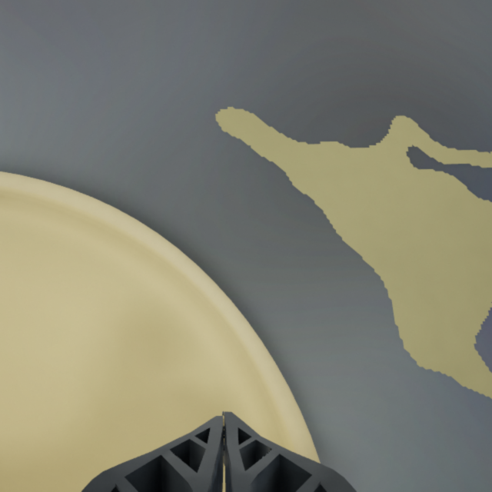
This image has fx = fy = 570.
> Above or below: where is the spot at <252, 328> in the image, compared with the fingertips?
The spot at <252, 328> appears above the fingertips in the image.
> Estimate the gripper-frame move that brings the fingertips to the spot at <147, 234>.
My fingers reach the spot at <147, 234> once I move 3.6 cm to the left, 2.8 cm up and 14.0 cm forward.
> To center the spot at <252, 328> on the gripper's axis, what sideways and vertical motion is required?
In the gripper's own frame, pointing the fingers straight at the spot at <252, 328> calls for a shift of 1.0 cm to the right and 1.2 cm down.
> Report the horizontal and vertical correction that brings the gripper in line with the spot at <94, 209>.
You point straight at the spot at <94, 209> after moving 5.9 cm to the left and 3.9 cm up.
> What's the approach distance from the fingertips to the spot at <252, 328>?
Projected onto the approach axis, the distance from the fingertips to the spot at <252, 328> comes to 13.0 cm.
